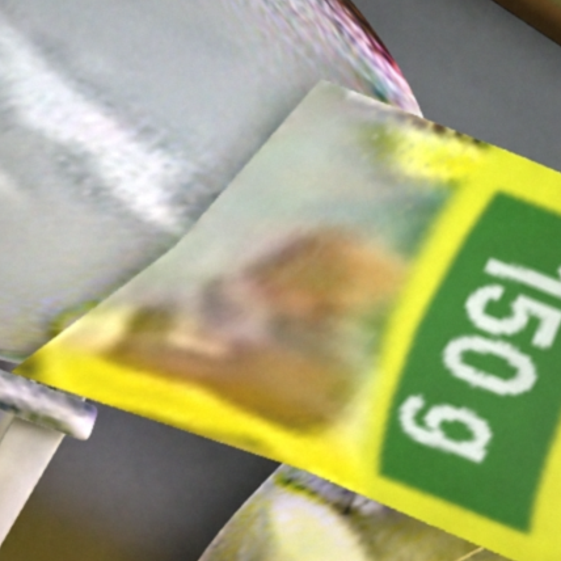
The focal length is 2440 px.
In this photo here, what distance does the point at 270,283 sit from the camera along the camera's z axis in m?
0.66

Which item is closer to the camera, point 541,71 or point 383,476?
point 383,476

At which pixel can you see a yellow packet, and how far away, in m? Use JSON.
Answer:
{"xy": [277, 323], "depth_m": 0.657}

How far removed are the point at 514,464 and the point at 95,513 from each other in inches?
6.02

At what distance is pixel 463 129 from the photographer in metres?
0.77

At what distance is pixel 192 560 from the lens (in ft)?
2.47

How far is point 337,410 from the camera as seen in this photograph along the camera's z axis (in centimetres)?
65.9

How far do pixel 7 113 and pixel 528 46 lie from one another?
0.647ft

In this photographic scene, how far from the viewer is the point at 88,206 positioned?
2.167 feet

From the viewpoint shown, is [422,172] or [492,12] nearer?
[422,172]

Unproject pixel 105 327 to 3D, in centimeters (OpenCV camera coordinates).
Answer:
(-4.7, 1.3, 65.7)

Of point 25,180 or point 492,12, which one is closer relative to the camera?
point 25,180

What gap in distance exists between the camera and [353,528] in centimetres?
70.6

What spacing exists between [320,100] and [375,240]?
0.04 meters

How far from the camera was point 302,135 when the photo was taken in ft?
2.18

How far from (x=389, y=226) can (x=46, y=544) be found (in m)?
0.17

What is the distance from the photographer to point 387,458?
0.66 meters

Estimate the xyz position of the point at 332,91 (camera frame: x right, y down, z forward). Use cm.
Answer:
(1.4, -5.2, 66.9)
